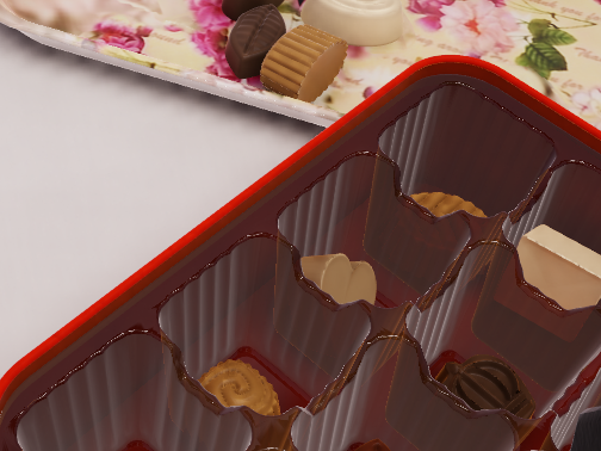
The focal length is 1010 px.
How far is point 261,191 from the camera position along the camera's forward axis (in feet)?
0.87

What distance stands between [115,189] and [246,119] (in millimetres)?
56

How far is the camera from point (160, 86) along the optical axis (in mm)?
361

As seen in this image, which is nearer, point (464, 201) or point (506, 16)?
point (464, 201)

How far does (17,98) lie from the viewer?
1.143ft

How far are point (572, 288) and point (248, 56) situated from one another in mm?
138

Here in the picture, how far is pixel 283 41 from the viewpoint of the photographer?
1.147ft

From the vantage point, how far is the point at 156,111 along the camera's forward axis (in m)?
0.35

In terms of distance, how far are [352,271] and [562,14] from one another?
0.589 ft

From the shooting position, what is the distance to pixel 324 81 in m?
0.36

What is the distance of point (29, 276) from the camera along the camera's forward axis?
11.91 inches

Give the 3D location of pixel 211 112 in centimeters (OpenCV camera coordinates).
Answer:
(-3.1, -4.0, 35.6)

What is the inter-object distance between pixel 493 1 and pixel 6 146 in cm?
20.1

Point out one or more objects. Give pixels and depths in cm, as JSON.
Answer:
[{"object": "small fluted caramel chocolate", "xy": [289, 68], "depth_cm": 34.5}, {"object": "white swirl chocolate", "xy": [357, 2], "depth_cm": 37.5}]

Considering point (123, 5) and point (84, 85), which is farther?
point (123, 5)

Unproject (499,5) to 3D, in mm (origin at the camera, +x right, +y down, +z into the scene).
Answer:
(79, -88, 409)

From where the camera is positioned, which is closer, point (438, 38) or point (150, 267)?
point (150, 267)

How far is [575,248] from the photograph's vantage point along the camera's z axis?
0.30 m
